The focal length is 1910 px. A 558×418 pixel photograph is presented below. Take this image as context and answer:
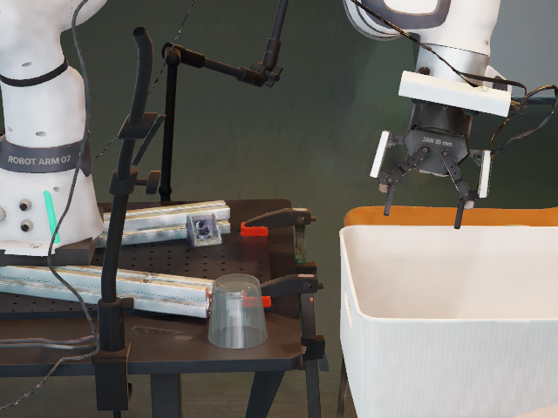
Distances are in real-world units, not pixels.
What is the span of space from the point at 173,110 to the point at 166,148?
0.207ft

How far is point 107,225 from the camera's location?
2733 millimetres

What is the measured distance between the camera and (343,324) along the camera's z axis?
2450 mm

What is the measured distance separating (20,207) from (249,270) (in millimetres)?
332

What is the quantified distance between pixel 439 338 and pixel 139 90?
1.489ft

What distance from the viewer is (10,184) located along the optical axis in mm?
2566

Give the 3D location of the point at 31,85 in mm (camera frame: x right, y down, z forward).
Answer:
(-325, -162, 2508)

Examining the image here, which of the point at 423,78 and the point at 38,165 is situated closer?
the point at 423,78

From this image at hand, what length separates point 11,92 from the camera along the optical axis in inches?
99.59

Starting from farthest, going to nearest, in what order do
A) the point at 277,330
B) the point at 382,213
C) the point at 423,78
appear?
the point at 382,213 → the point at 277,330 → the point at 423,78

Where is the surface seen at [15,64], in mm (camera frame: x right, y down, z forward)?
(-344, -188, 2487)

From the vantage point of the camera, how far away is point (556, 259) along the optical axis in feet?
8.241

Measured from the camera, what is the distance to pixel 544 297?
2529 millimetres

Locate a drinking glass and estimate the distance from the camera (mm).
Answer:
(237,308), 2415 mm

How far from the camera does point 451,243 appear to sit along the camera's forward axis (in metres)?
2.495

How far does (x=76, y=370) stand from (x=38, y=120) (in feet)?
1.160

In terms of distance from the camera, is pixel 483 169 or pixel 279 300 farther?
pixel 279 300

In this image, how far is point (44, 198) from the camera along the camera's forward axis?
100.54 inches
